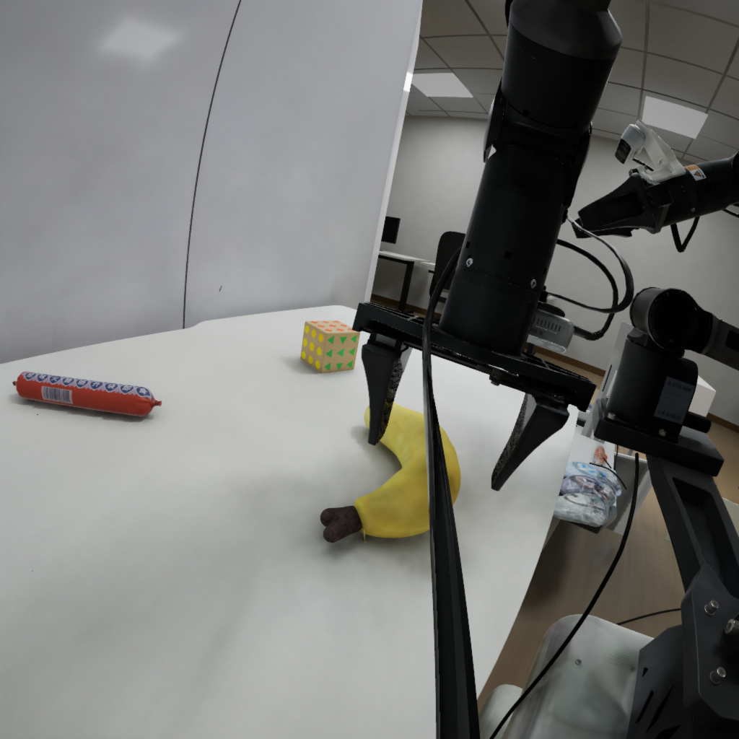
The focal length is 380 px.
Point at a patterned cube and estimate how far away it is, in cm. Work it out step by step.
Position in the image: (324, 348)
Edges: (302, 343), (357, 350)
Size in the image = sqrt((357 - 302)^2 + (350 - 343)^2) = 55 px
Physical size ≈ 7.7 cm
Distance = focal length * physical size / size in the image = 380 * 7.7 / 55 = 53.2 cm
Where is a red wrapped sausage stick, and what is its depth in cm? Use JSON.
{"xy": [100, 392], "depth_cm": 29.2}
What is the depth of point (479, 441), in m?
0.40
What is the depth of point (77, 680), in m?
0.10
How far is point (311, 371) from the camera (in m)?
0.50
